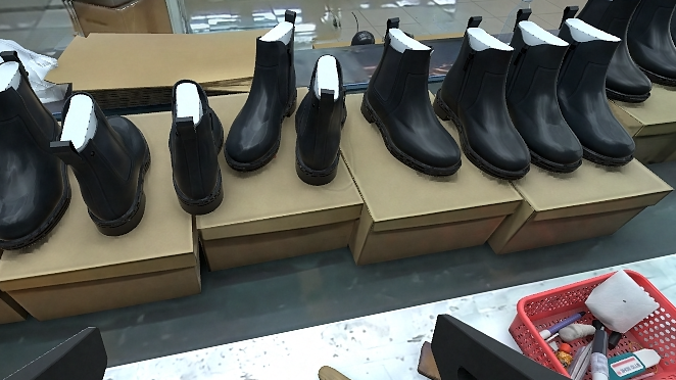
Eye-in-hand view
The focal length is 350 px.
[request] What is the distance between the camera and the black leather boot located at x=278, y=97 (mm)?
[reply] Roughly 599 millimetres from the viewpoint.
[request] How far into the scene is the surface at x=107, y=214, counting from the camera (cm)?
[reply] Around 41.8 centimetres.
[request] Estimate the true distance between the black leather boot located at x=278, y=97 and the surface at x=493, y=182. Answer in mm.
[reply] About 386 millimetres.
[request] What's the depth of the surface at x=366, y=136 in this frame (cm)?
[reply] It's 67.5 centimetres away.
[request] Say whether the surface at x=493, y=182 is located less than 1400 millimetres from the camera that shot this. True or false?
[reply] true
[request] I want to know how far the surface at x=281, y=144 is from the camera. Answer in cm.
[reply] 63.0 centimetres.
